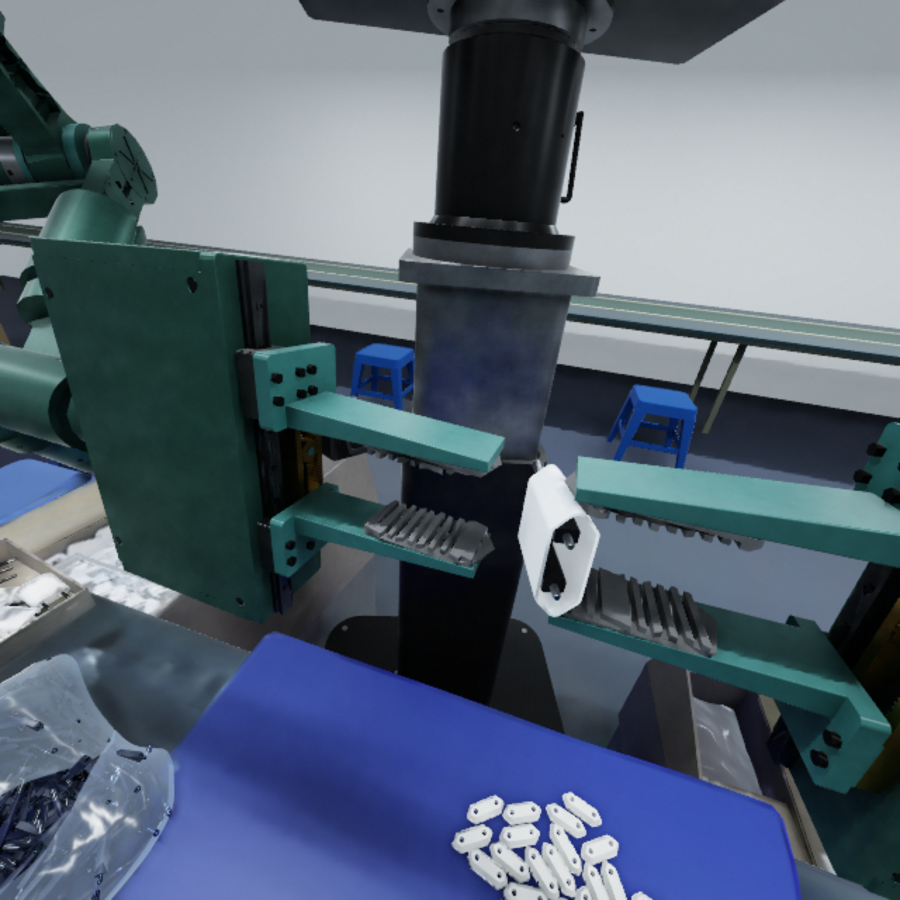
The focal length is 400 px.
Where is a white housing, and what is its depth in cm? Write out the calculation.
Position in the image: (539, 516)
Endpoints: (540, 469), (576, 604)
Apparent span = sqrt((576 - 540)^2 + (604 - 469)^2) = 140 px
Physical span: about 4.2 cm
Depth = focal length * physical span / apparent span = 400 * 4.2 / 140 = 12.0 cm
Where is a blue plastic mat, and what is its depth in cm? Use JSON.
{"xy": [269, 823], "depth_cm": 31.6}
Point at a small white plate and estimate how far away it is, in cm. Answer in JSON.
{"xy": [490, 866], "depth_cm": 30.0}
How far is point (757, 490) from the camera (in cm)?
10.6
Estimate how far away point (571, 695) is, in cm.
116.5
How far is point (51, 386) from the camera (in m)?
0.178
